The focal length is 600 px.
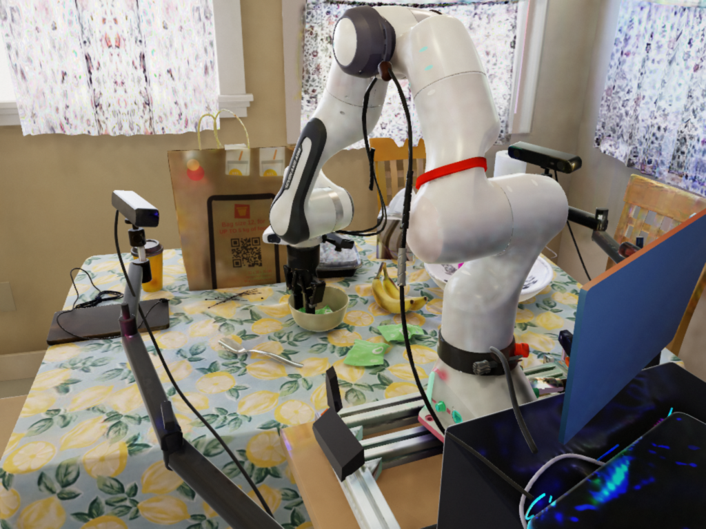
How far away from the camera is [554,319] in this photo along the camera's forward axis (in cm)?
148.4

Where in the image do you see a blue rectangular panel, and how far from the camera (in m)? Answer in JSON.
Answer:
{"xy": [662, 279], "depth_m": 0.607}

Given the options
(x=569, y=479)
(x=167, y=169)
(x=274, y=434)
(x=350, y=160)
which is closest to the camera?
(x=569, y=479)

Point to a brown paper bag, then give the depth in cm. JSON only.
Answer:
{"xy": [229, 180], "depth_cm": 152.8}

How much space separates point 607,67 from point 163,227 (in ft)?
6.254

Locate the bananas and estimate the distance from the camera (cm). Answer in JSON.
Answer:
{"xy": [391, 303], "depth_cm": 148.8}

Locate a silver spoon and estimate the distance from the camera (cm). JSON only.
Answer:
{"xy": [234, 347], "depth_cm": 135.3}

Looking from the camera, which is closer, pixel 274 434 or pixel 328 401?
pixel 328 401

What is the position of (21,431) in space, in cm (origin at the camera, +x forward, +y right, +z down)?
(110.3, -60.7, 30.6)

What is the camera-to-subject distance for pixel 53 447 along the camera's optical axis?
106.5cm

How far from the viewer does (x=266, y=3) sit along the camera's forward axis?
7.096ft

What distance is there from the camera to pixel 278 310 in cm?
149.7

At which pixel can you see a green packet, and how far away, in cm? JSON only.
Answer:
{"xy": [370, 353], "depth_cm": 130.8}

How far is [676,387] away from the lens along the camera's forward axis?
0.781m

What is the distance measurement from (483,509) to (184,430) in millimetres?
640

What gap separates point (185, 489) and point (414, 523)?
0.473 metres

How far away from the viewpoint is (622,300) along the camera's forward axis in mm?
553

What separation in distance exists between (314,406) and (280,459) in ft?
0.380

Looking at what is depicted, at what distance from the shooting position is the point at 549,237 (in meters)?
0.863

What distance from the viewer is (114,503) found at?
1071 mm

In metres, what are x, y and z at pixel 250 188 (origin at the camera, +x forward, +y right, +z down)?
(1.547, -0.263, -0.196)

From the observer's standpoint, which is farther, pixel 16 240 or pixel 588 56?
pixel 588 56
